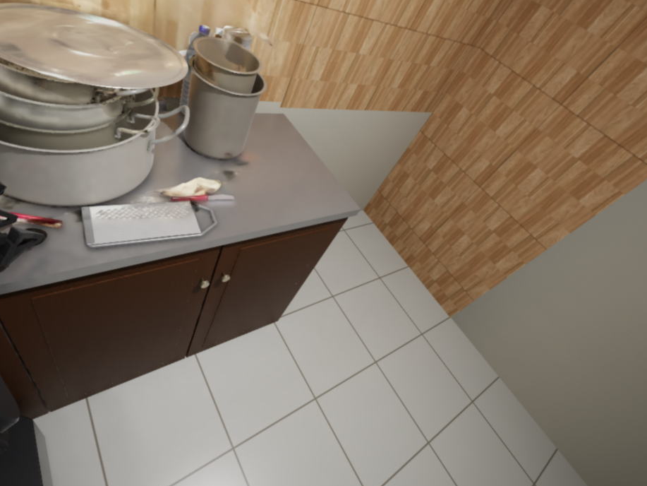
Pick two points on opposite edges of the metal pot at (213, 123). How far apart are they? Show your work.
Physical span ≈ 17.7 cm
Edge pixels: (187, 101), (252, 119)
Span in the image = sqrt((252 - 187)^2 + (119 - 101)^2) = 67 px
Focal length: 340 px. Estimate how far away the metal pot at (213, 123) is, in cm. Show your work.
Depth = focal length * physical span / span in the image = 340 * 17.7 / 67 = 89.8 cm
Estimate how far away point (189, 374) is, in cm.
137.6
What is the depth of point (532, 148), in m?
1.605
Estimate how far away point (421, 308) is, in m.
2.084
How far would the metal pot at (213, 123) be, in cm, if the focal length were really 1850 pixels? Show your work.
Depth = focal length * physical span / span in the image = 1850 * 17.7 / 67 = 488.7 cm
